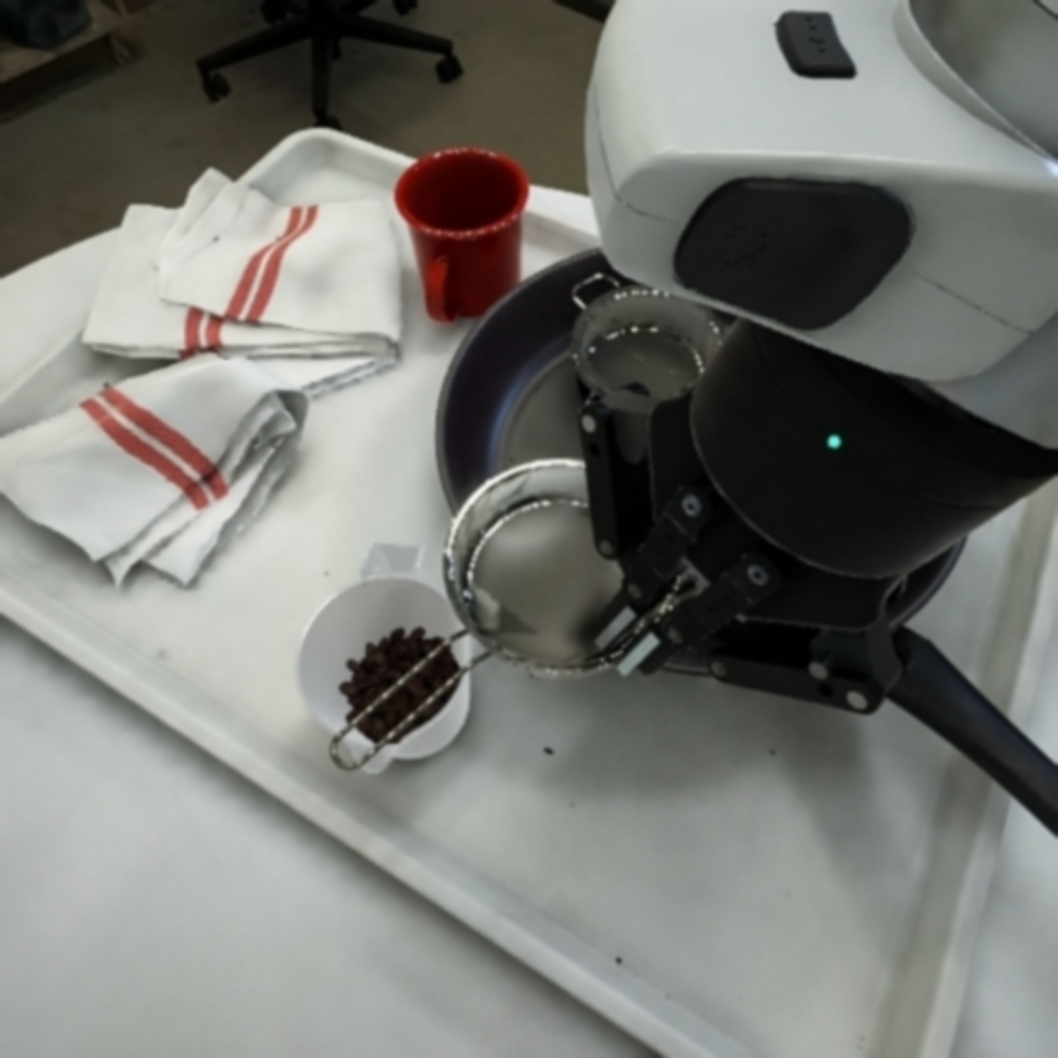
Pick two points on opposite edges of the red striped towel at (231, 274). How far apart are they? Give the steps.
True size ≈ 22.3 cm
Edges: (111, 247), (402, 313)
Size in the image = sqrt((402 - 111)^2 + (313 - 247)^2) = 298 px
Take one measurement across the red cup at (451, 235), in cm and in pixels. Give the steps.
True size ≈ 7.9 cm
Edges: (412, 247), (522, 216)
Size in the image = sqrt((522 - 412)^2 + (247 - 216)^2) = 114 px
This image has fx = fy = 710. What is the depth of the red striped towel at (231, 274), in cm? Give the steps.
Distance = focal length * true size / size in the image = 710 * 22.3 / 298 = 53.1 cm
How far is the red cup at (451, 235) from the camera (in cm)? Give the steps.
Distance = focal length * true size / size in the image = 710 * 7.9 / 114 = 49.2 cm
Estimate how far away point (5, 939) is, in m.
0.354
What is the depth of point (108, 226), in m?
1.717
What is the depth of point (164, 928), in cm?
35.5
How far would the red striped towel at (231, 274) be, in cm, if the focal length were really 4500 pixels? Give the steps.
Distance = focal length * true size / size in the image = 4500 * 22.3 / 298 = 336.7 cm
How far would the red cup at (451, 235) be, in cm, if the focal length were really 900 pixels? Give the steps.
Distance = focal length * true size / size in the image = 900 * 7.9 / 114 = 62.4 cm
